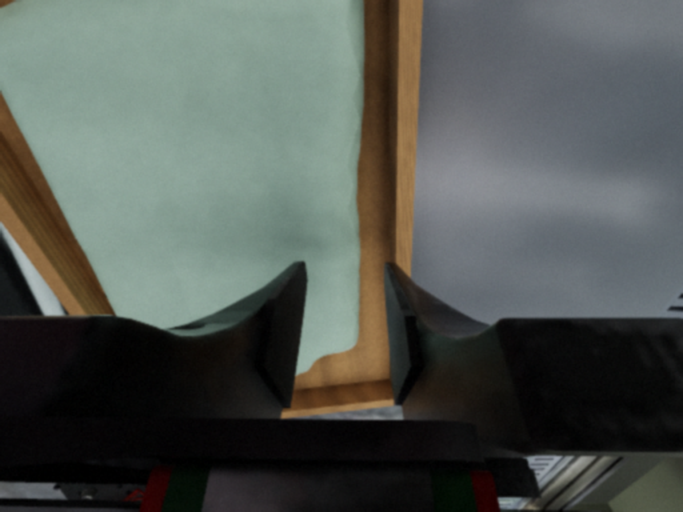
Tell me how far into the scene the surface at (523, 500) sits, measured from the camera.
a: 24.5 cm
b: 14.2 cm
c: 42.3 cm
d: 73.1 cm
c
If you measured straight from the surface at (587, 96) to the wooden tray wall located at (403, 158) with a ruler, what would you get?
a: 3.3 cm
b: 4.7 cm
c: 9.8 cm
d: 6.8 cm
c
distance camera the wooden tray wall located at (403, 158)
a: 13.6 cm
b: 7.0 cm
a
